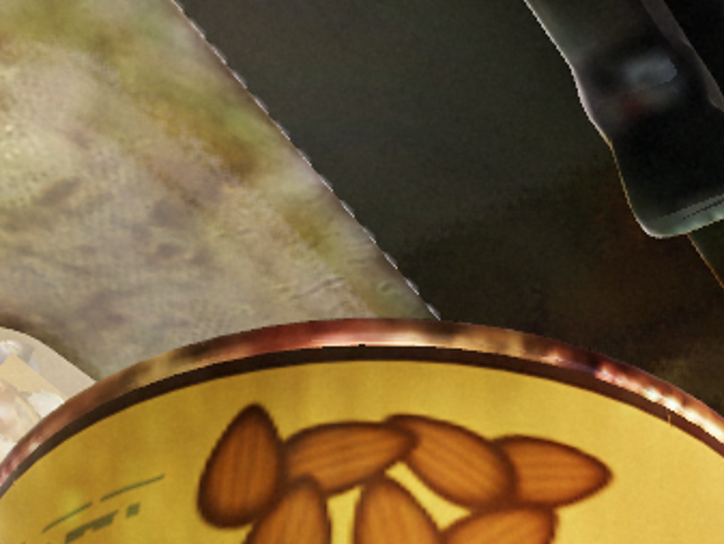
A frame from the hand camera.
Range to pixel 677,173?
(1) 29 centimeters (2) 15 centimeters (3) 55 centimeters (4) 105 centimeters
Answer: (1) 29 centimeters
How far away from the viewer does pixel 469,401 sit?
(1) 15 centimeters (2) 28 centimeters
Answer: (1) 15 centimeters
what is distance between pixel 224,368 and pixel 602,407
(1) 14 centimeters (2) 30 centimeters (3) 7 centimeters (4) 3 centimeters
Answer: (4) 3 centimeters
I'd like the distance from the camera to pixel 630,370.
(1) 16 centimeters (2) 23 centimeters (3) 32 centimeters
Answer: (1) 16 centimeters
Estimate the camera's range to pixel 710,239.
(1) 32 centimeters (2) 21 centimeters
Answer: (1) 32 centimeters
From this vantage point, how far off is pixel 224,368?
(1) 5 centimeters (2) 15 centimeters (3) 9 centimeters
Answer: (2) 15 centimeters
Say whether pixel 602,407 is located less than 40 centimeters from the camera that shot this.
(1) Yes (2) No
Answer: (1) Yes
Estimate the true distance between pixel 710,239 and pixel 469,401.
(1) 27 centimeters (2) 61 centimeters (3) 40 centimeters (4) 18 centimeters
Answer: (4) 18 centimeters
